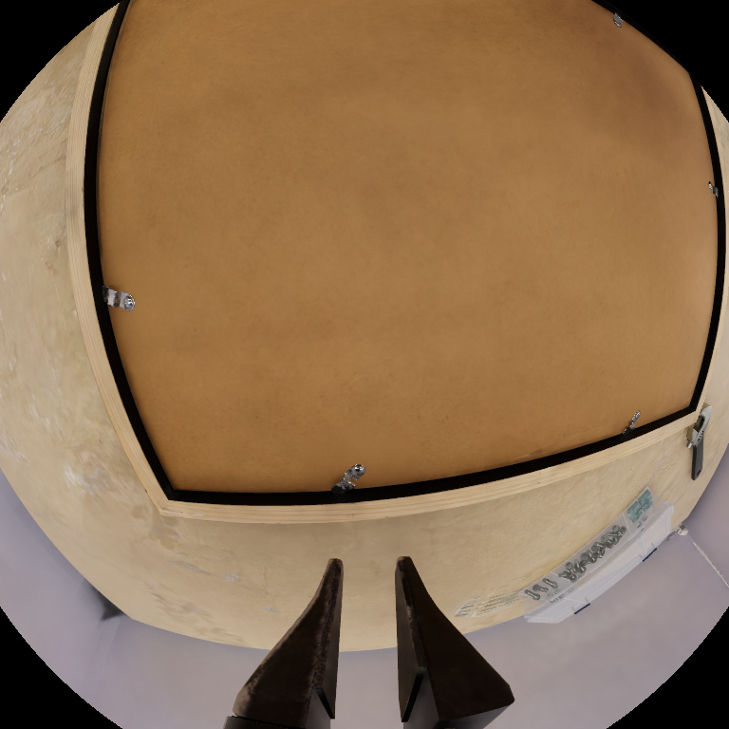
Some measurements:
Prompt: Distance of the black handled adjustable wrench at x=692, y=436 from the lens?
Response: Around 7.0 inches

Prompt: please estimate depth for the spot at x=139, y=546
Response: Around 7.2 inches

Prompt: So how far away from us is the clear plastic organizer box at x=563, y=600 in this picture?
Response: Around 7.9 inches

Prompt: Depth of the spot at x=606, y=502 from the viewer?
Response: Around 7.9 inches

